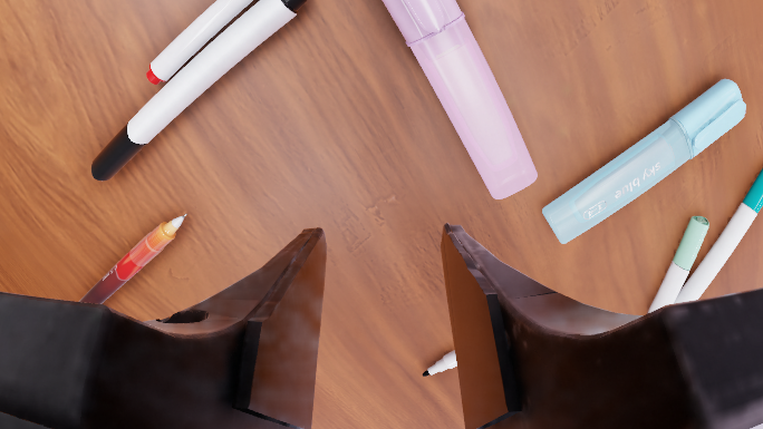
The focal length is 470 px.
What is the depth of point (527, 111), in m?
0.19
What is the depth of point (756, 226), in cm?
23.3
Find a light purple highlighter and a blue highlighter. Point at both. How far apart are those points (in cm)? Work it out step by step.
Light purple highlighter: pixel (505, 176), depth ≈ 19.1 cm
Blue highlighter: pixel (673, 137), depth ≈ 18.7 cm
Difference across the image ≈ 8.5 cm
Depth difference = 19.1 - 18.7 = 0.4 cm
Straight-line distance = sqrt(difference across the image^2 + depth difference^2) = sqrt(8.5^2 + 0.4^2) = 8.5 cm
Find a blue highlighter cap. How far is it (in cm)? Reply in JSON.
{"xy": [698, 122], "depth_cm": 18.2}
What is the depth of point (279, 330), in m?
0.08
